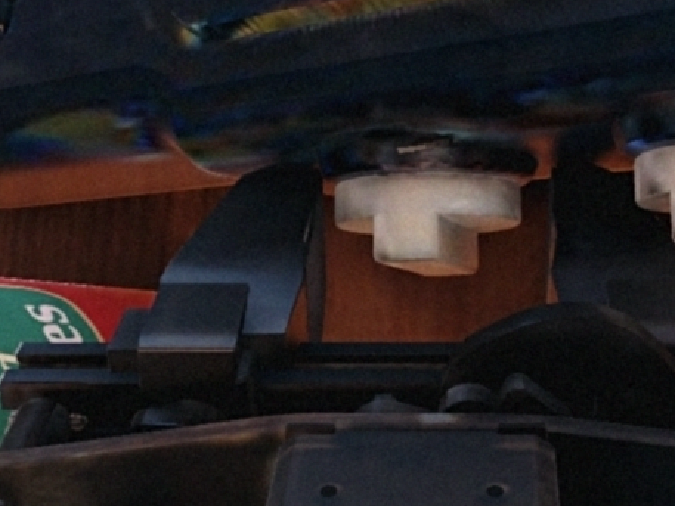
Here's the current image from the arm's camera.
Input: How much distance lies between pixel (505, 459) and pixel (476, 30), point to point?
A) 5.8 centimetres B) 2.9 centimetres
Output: A) 5.8 centimetres
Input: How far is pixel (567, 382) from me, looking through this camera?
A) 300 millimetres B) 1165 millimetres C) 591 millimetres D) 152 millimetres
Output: D) 152 millimetres
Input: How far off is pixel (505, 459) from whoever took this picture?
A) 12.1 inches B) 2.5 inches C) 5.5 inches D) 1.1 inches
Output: C) 5.5 inches
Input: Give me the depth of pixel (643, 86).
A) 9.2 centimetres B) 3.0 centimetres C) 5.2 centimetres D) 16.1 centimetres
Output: D) 16.1 centimetres
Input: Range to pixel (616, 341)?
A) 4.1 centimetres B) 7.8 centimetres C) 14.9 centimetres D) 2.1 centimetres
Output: C) 14.9 centimetres
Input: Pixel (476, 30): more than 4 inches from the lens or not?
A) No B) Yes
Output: B) Yes
